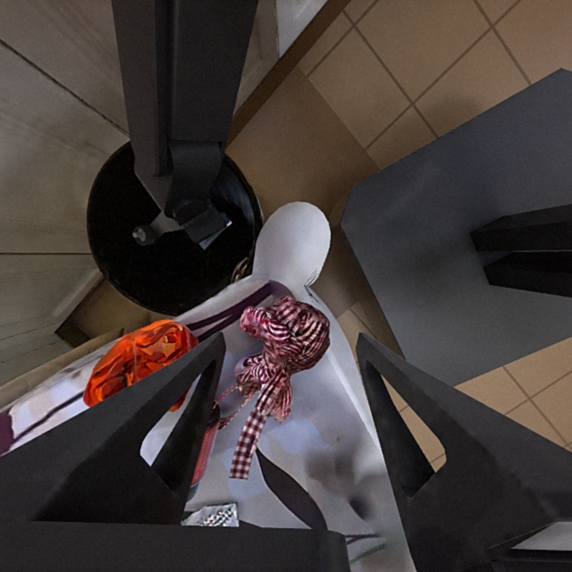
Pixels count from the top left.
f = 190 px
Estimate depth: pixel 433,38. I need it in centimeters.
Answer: around 59 cm
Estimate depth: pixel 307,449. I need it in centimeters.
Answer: around 15 cm
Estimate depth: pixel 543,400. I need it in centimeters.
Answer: around 79 cm
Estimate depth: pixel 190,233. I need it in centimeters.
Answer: around 33 cm
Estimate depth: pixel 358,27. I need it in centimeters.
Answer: around 60 cm
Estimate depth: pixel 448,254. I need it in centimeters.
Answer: around 46 cm
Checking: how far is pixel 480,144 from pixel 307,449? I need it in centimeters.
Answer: around 67 cm
